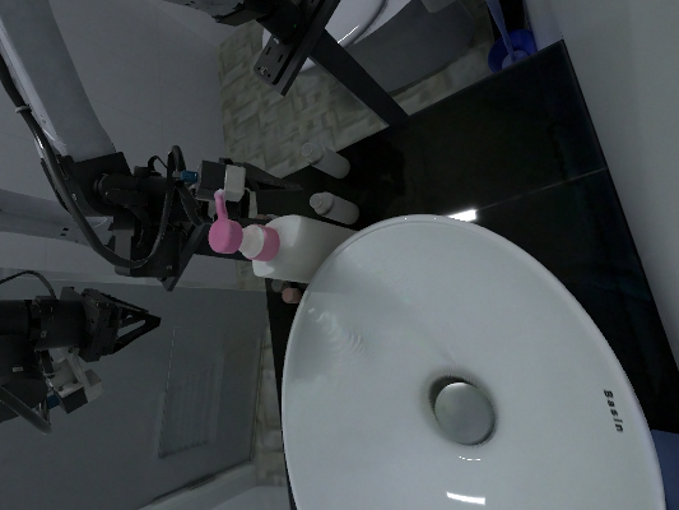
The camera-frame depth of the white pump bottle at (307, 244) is forty-one centimetres.
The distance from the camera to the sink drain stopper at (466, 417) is forty-three centimetres.
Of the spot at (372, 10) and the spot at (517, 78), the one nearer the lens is the spot at (517, 78).
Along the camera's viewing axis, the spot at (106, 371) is one hundred thirteen centimetres out.
